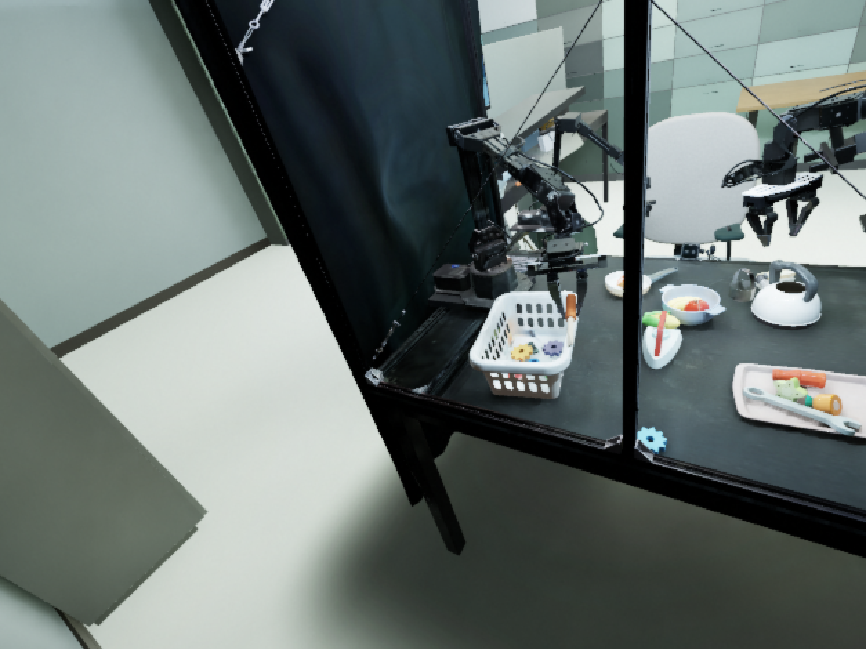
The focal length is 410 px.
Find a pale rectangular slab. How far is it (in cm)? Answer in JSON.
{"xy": [859, 402], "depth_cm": 69.7}
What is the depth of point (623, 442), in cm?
66.9
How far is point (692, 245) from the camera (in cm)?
116.1
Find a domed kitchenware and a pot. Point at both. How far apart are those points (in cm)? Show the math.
Domed kitchenware: at (781, 304), depth ≈ 86.5 cm
Pot: at (707, 315), depth ≈ 90.8 cm
Offset in the image plane ≈ 13.1 cm
Depth offset = 90.8 - 86.5 = 4.3 cm
Straight-line distance = √(offset in the image plane² + depth offset²) = √(13.1² + 4.3²) = 13.8 cm
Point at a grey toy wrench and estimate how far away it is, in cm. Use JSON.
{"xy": [815, 414], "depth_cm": 67.4}
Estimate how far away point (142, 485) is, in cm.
148.0
